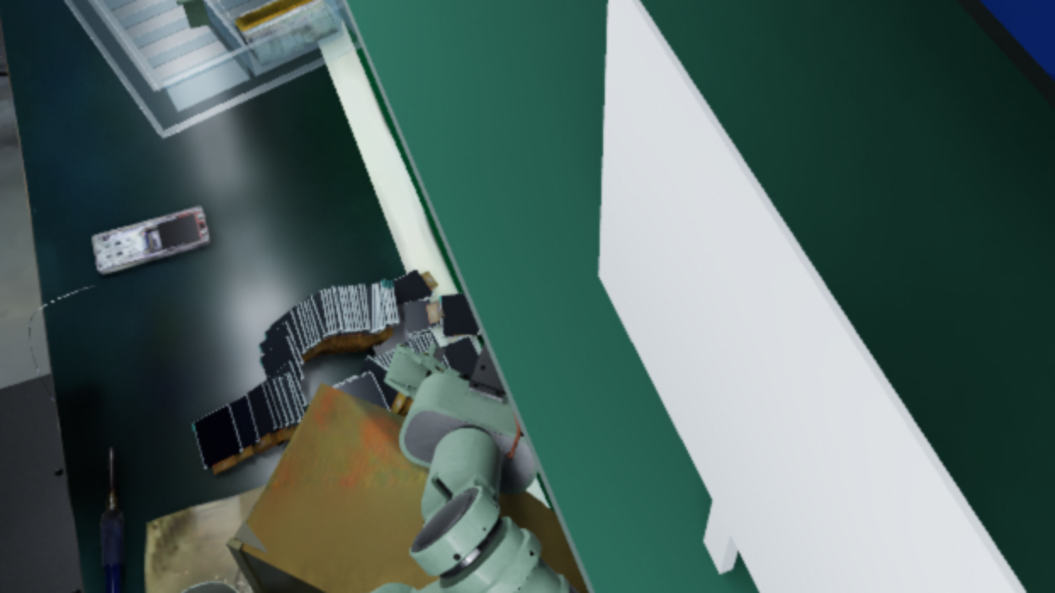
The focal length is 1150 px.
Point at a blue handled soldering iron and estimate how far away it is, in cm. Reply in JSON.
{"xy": [112, 587], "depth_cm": 110.8}
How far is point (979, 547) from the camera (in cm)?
33.0
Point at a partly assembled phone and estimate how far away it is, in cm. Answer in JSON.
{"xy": [148, 233], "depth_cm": 138.0}
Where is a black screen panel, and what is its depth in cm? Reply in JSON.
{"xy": [220, 429], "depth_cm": 121.9}
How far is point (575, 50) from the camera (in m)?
0.862
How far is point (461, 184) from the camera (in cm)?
78.1
